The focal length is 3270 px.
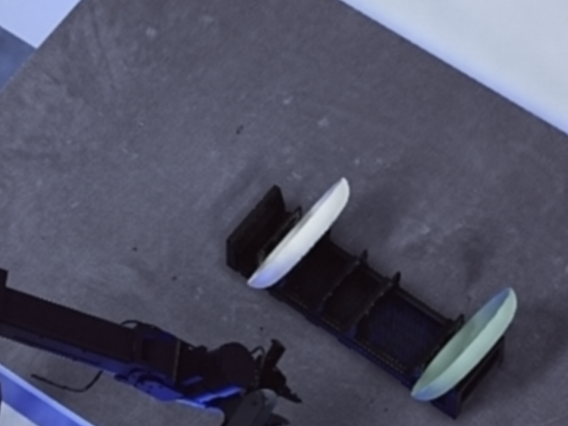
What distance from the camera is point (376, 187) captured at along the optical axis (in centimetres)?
468.3

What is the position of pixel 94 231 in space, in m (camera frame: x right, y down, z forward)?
(-0.269, 0.026, 4.652)

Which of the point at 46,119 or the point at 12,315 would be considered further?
the point at 46,119

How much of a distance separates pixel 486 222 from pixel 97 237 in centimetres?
55.2

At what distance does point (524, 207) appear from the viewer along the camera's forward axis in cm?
466.5

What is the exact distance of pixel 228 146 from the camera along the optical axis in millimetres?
4718

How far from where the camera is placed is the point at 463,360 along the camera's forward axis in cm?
434.8

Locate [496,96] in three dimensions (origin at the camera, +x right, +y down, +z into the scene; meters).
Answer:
(0.308, -0.169, 4.755)

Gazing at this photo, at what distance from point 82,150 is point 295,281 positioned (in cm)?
37.6

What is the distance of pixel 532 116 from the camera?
15.545 feet

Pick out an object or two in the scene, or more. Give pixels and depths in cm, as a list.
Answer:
- green plate [498,312]: 436.6 cm
- off-white plate [314,222]: 443.4 cm
- black plate rack [373,301]: 450.7 cm

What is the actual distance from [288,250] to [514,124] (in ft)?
1.565

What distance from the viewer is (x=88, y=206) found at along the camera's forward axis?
183.92 inches

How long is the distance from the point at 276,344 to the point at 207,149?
20.63 inches

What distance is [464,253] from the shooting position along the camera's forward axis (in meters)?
4.630

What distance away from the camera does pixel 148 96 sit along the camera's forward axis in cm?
476.0

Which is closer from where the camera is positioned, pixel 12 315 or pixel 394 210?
pixel 12 315
